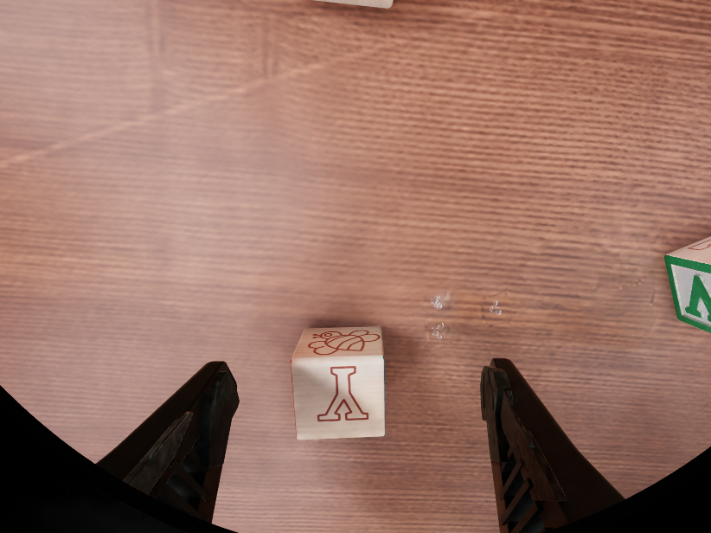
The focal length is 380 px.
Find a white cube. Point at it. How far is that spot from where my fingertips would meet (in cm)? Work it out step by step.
Where the fingertips would meet: at (359, 372), depth ~ 10.8 cm
White cube: at (337, 390), depth ~ 12.3 cm
Forward = object depth - fingertip depth = 12.3 - 10.8 = 1.5 cm
Right of the fingertips ~ -0.8 cm
Down from the fingertips ~ 1.0 cm
Straight-line distance = sqrt(forward**2 + right**2 + down**2) = sqrt(1.5**2 + (-0.8)**2 + 1.0**2) = 2.0 cm
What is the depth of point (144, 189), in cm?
13.3
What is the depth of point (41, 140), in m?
0.13
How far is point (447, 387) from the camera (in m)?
0.16
